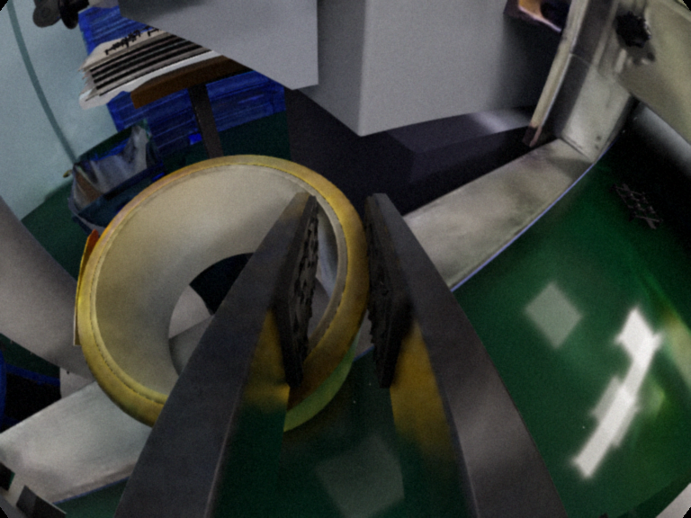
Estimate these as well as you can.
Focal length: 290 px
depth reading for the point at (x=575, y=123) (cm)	22
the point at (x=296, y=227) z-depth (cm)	6
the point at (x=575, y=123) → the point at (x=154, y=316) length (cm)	39
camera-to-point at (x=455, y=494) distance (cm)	2
